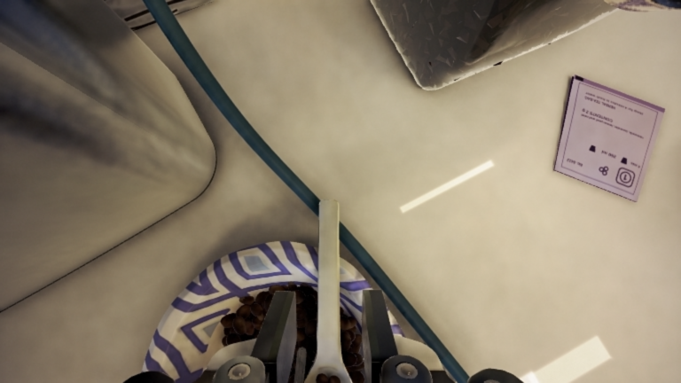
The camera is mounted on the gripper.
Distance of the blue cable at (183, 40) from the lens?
13.8 cm
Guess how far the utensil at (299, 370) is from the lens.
18.9 cm
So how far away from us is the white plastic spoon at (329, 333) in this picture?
17.7 cm
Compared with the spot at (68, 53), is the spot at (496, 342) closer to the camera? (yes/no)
no
